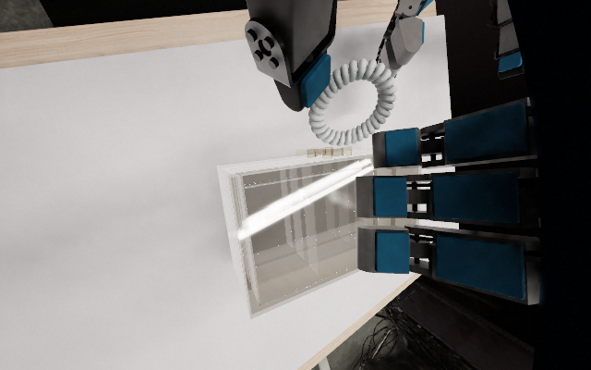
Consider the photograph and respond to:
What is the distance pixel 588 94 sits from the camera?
1.7cm

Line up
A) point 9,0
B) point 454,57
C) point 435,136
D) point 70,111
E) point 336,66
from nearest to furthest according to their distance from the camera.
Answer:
point 435,136
point 70,111
point 336,66
point 9,0
point 454,57

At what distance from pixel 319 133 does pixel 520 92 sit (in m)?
1.471

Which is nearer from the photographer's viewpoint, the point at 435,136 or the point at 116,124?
the point at 435,136

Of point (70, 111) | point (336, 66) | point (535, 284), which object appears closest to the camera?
point (535, 284)

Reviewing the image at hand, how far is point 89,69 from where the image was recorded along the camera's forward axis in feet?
0.616

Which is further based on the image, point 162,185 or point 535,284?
point 162,185

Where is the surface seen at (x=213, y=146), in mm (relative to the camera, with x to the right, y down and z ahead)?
(-98, -46, 243)

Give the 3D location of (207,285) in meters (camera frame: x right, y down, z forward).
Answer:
(-0.116, 0.132, 0.265)

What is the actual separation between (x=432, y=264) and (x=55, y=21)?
25.45 inches

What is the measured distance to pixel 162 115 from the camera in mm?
217

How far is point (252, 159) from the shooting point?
26.6 centimetres

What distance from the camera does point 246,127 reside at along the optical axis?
25.6 centimetres

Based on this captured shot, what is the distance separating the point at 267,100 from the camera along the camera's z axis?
0.862 feet

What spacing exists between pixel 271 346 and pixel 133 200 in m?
0.297

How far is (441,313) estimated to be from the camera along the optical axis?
4.170 feet

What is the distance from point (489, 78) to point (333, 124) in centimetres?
133.7

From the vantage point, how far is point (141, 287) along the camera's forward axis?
9.17 inches

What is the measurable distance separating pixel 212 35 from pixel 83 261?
0.933 ft

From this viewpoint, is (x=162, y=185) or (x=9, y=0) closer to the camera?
(x=162, y=185)

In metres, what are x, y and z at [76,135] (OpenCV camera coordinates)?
(-0.207, -0.047, 0.191)

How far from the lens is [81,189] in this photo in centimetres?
19.8

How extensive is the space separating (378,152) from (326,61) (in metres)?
0.068
